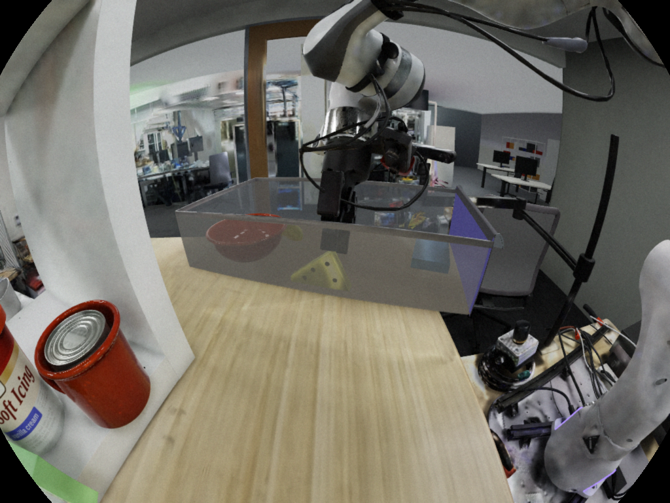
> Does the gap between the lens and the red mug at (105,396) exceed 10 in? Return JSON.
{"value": false}
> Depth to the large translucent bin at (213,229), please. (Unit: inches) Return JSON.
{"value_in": 15.1}
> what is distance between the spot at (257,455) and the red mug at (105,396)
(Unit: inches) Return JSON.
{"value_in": 5.2}
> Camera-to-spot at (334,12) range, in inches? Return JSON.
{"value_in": 8.9}
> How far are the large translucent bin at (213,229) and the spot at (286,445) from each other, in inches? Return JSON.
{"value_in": 12.8}
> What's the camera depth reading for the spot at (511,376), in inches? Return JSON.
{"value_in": 18.2}
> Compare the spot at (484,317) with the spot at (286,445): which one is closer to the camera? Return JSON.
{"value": "spot at (286,445)"}
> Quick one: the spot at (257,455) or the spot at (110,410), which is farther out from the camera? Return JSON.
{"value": "spot at (257,455)"}
